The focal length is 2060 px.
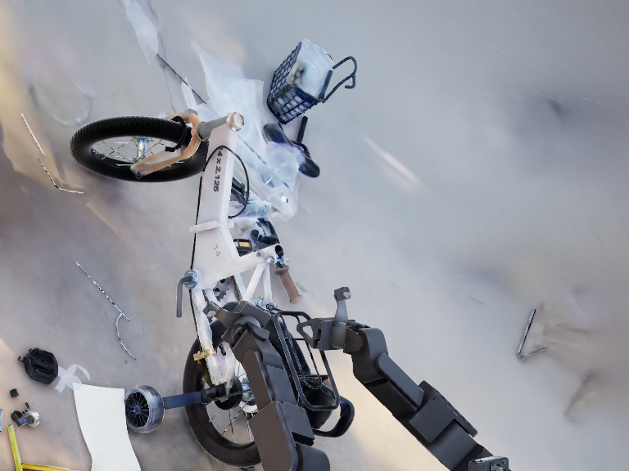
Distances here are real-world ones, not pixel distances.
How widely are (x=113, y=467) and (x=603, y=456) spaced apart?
190.9 cm

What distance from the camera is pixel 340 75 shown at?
5.957 m

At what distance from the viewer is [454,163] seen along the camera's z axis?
6146mm

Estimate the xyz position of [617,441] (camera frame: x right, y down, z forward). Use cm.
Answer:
(87.3, 59.7, 594.2)

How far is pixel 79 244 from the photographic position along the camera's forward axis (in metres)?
4.748

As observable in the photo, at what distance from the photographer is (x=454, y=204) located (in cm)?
602.3

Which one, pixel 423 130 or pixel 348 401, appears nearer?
pixel 348 401

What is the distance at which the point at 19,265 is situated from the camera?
4565 mm

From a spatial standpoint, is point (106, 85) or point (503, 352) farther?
point (503, 352)

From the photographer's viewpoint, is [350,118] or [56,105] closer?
[56,105]

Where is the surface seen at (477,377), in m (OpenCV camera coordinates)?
(0.446, 0.388, 5.615)

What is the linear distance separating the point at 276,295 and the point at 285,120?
628mm

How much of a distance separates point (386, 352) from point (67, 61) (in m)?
1.227

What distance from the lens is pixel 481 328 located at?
576.3 centimetres

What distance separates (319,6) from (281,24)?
23.9 centimetres

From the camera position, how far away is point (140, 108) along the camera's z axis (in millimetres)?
5192

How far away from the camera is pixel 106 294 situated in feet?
15.464
